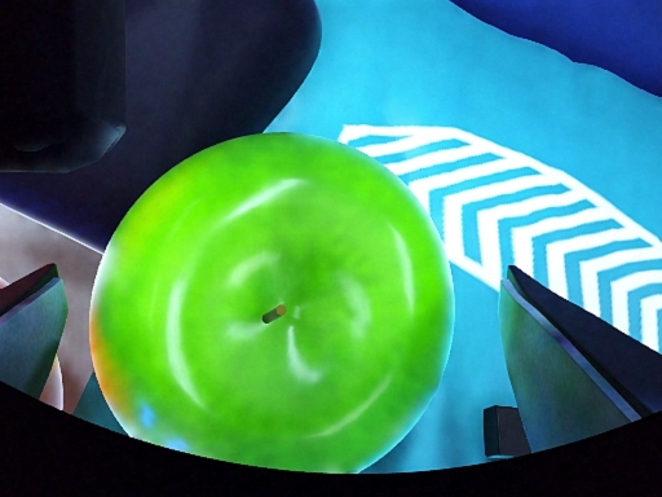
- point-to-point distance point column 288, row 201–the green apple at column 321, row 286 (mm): 18
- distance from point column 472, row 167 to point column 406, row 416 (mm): 93
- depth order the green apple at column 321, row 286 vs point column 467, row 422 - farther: point column 467, row 422
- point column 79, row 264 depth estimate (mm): 215
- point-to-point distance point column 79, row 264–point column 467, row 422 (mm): 135
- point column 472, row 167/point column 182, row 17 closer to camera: point column 182, row 17
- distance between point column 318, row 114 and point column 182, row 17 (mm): 48
